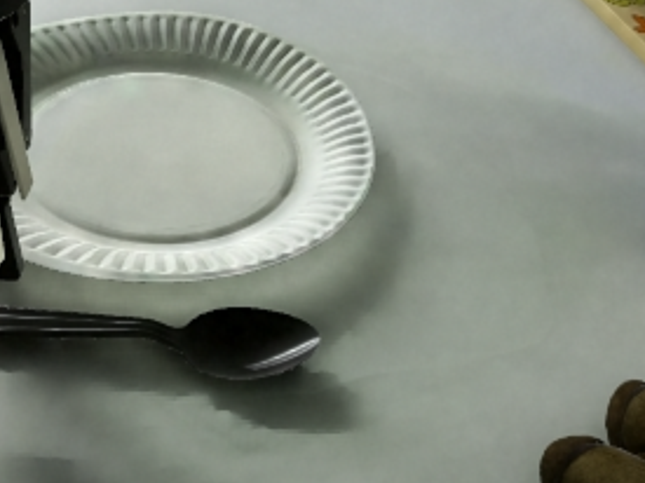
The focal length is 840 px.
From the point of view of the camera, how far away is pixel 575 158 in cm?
49.7

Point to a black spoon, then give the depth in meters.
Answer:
[240,336], 0.359 meters

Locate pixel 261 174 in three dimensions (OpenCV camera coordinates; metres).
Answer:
(-0.031, -0.034, 0.437)

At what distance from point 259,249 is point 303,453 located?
3.91 inches

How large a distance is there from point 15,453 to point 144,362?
5.8 cm

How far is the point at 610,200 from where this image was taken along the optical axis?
0.472m

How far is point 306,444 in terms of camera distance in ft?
1.077

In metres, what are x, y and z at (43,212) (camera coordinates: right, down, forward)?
(-0.127, -0.013, 0.398)

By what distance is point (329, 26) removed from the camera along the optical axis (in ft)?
1.858

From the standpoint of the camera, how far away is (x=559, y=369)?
1.224ft

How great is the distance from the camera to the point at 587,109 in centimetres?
54.1

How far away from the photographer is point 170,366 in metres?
0.347

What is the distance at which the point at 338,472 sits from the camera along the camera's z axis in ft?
1.053

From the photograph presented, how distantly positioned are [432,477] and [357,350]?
0.066m

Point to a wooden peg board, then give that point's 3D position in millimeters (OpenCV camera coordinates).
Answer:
(615, 1), at (229, -188, 638)
